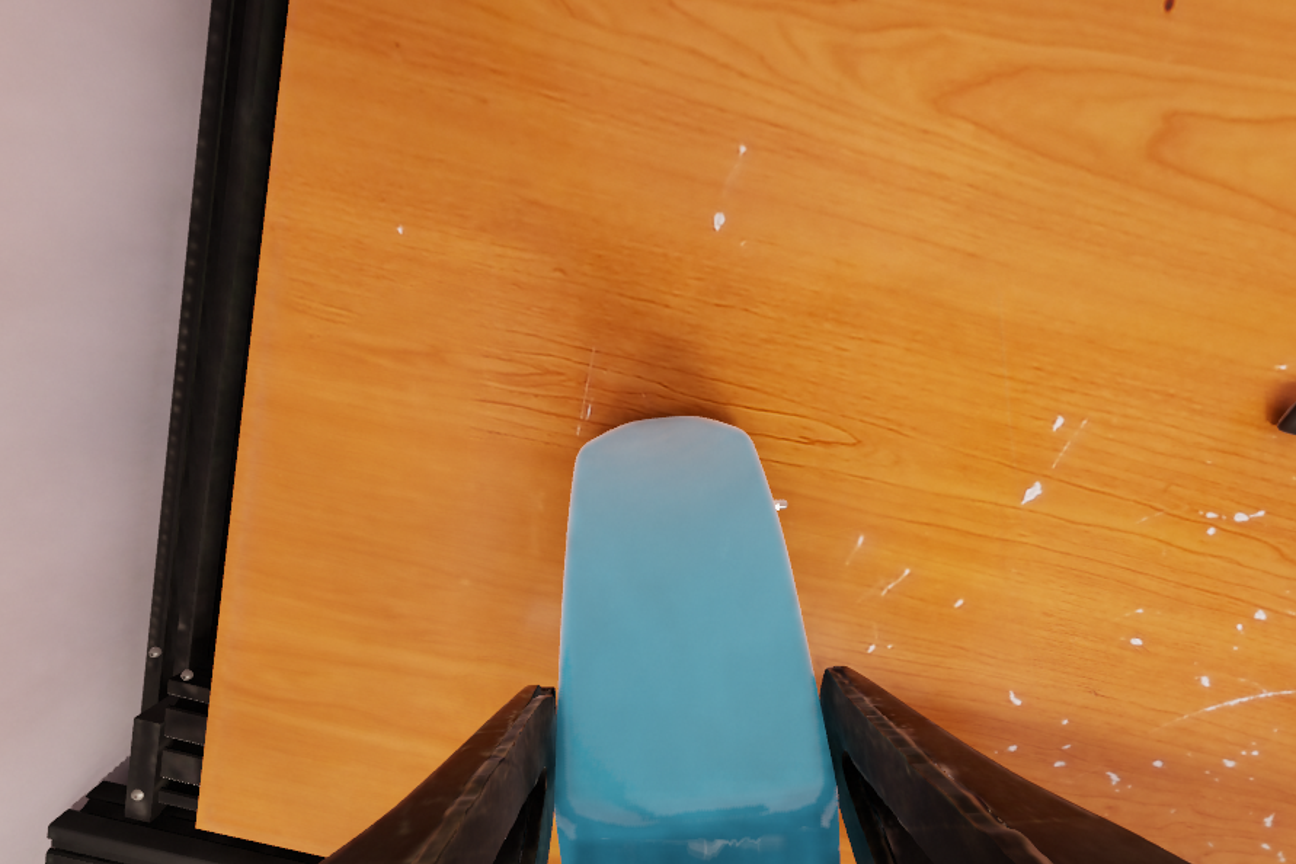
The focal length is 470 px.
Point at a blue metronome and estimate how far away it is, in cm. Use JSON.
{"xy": [656, 838], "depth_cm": 6.0}
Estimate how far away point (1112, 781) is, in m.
0.279
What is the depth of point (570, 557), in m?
0.125
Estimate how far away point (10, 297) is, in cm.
21.6
